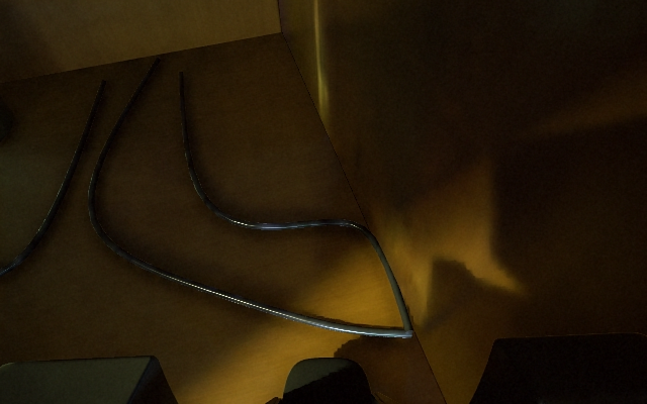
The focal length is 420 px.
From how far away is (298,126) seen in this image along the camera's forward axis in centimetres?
27.2

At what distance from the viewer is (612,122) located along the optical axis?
0.062m

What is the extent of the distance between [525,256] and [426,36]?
0.062 meters

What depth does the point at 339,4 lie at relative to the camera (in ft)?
0.583

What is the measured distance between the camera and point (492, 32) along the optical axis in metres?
0.084

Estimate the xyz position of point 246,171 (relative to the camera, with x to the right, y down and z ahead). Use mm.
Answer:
(-46, -18, 249)

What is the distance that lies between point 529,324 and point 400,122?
0.247 ft

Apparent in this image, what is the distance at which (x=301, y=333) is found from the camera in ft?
0.611

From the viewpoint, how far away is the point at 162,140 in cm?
26.7

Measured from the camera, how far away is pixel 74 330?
19.0 centimetres

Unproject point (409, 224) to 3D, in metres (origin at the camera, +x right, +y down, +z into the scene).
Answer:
(0.033, 0.009, 0.158)

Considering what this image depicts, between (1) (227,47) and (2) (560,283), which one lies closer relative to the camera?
(2) (560,283)

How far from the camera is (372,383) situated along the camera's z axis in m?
0.172

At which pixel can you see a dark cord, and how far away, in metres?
[2,272], 0.207 metres

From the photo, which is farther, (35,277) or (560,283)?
(35,277)

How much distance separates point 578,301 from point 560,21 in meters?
0.050

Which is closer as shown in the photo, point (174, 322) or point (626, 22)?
point (626, 22)

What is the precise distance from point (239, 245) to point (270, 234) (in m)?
0.017
